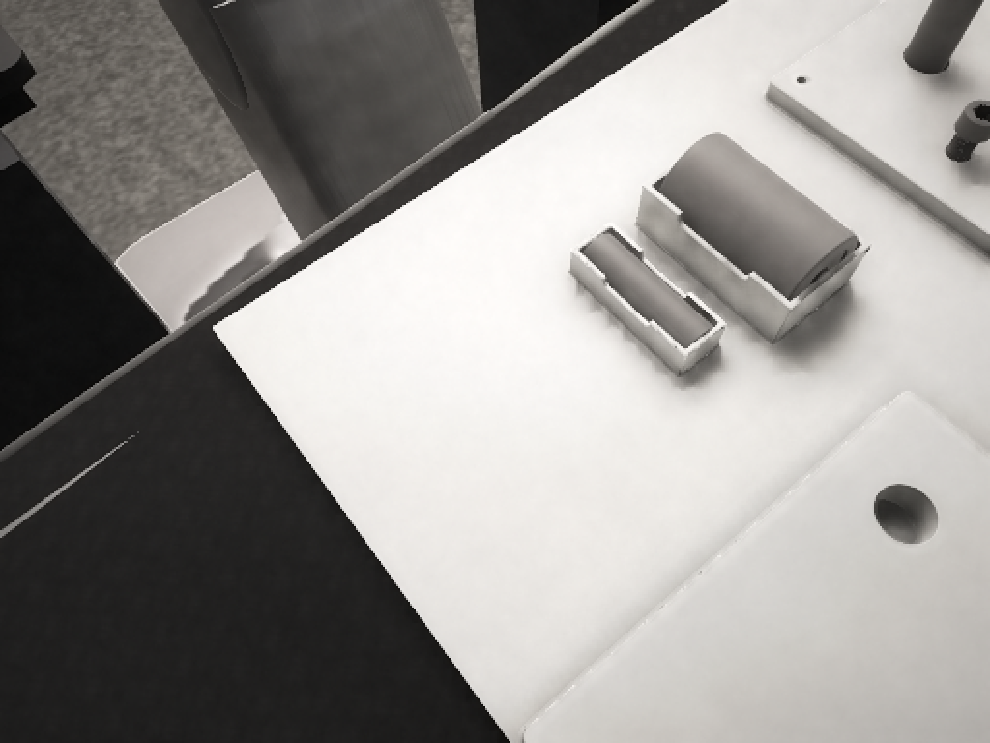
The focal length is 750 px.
the thin gray rod end-to-end length:
49 millimeters.
nearest to cam (the thick gray cylinder|the gray peg at (948, 14)):
The thick gray cylinder.
length estimate for the thick gray cylinder:
59 millimeters.
the thin gray rod width, estimated:
13 millimeters.
width of the thick gray cylinder:
30 millimeters.
